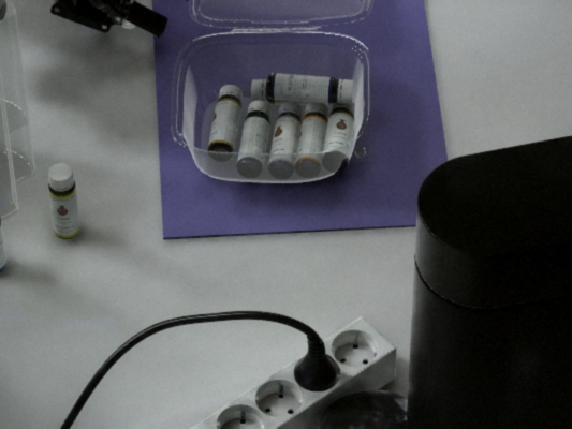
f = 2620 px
The black power cable at column 75, row 408 closer than 3 m to the lens?
A) Yes B) No
A) Yes

The black power cable at column 75, row 408 from the white bottle at column 260, row 120, distance?
A) 0.37 m B) 0.09 m C) 0.18 m D) 0.05 m
A) 0.37 m

How far away does the point at column 72, row 384 sit from the point where this was shot?
A) 4.85 m B) 2.21 m
B) 2.21 m

Need depth of the white bottle at column 260, row 120 from the camera.
A) 0.55 m B) 2.37 m C) 1.14 m D) 0.26 m
B) 2.37 m

Depth reading at the point at column 86, row 58?
A) 2.47 m B) 1.14 m
A) 2.47 m

Depth-wise, which is further back, the point at column 474, row 294 or the point at column 90, row 79?
A) the point at column 474, row 294 B) the point at column 90, row 79
B) the point at column 90, row 79

